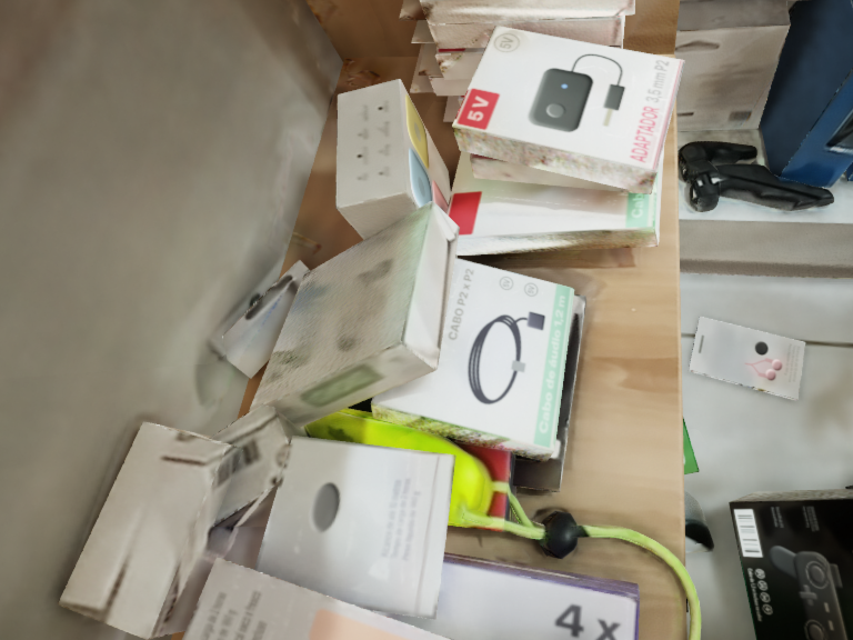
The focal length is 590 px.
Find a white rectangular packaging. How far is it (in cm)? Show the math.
Pixel: (370, 531)
Endpoints: (270, 515), (446, 537)
Apparent span = √((446 − 270)² + (537 − 515)²) = 177 px
Physical span ≈ 7.0 cm
Distance from the camera = focal length × physical span / apparent span = 590 × 7.0 / 177 = 23.3 cm
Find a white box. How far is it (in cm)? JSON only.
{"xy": [391, 322], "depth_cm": 23.5}
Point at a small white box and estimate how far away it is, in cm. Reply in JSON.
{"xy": [378, 123], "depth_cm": 29.3}
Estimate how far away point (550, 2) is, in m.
0.289
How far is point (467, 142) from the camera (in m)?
0.286
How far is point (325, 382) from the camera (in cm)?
24.2
